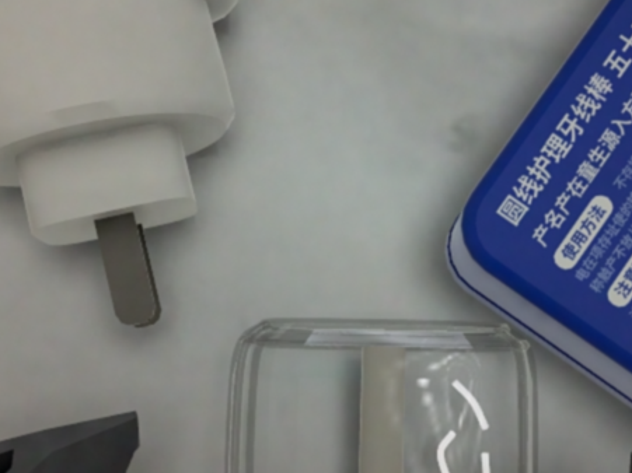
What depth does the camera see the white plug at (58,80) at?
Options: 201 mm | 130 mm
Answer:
130 mm
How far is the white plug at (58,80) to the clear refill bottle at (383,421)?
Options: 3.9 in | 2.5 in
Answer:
2.5 in
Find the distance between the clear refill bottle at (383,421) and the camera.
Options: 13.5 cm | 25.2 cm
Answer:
13.5 cm
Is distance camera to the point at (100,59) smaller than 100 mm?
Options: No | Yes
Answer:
No
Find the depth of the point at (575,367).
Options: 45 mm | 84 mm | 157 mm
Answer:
157 mm
